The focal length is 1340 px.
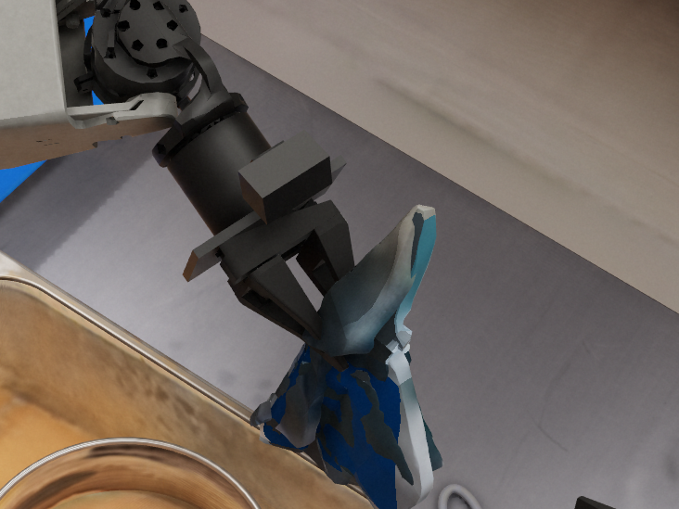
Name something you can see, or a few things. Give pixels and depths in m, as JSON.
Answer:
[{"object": "crumpled blue cloth", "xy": [384, 417], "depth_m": 0.765}]

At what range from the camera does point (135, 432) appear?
114.0 cm

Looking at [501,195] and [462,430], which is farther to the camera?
[501,195]

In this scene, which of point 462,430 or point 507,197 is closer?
point 462,430

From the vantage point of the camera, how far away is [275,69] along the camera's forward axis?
2.64 metres

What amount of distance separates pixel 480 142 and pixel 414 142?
130 mm

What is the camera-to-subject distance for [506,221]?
4.555 ft

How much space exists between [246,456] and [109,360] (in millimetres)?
138

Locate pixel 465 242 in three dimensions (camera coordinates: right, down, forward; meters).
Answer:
(0.128, -0.012, 1.365)

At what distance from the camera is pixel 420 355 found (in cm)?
127.5

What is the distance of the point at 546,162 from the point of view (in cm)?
258.5

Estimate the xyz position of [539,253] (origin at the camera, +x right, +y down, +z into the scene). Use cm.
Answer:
(20.4, -0.1, 136.8)

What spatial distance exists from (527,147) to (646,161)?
0.24 meters

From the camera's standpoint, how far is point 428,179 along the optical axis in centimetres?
140.9

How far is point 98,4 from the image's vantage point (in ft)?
2.47

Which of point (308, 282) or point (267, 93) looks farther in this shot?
point (267, 93)

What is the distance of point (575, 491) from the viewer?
1.21m

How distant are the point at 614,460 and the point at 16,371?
1.799 ft
